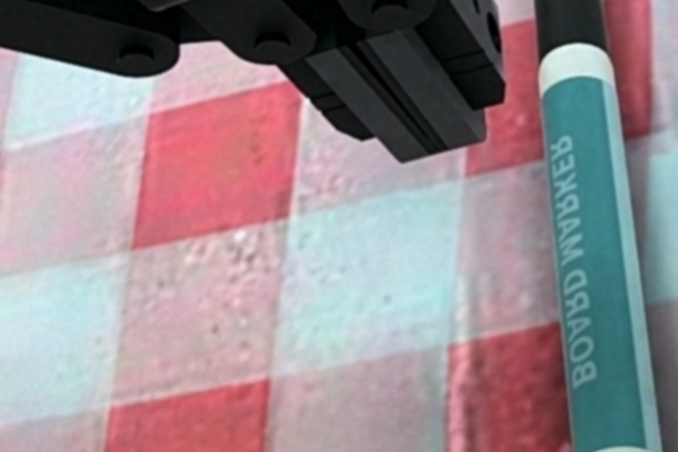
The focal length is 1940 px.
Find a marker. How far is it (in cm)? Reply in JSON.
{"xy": [618, 367], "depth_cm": 35.0}
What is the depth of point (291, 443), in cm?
39.0
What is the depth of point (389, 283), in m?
0.403
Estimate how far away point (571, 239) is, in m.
0.370
